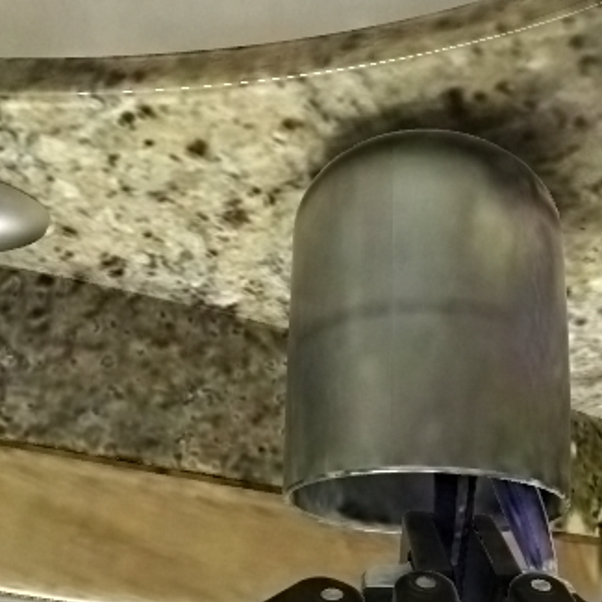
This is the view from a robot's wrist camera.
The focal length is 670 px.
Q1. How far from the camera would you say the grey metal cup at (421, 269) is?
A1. 16.4 cm

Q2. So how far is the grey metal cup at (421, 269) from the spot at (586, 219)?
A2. 10.4 cm

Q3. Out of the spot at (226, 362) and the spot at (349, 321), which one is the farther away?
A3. the spot at (226, 362)

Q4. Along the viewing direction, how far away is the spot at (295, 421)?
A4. 17.1 cm

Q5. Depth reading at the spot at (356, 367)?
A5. 15.9 cm

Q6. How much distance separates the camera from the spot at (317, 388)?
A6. 16.5 cm

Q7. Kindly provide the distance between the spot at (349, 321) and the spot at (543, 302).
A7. 5.1 cm

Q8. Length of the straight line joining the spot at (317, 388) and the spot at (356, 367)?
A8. 1.3 cm

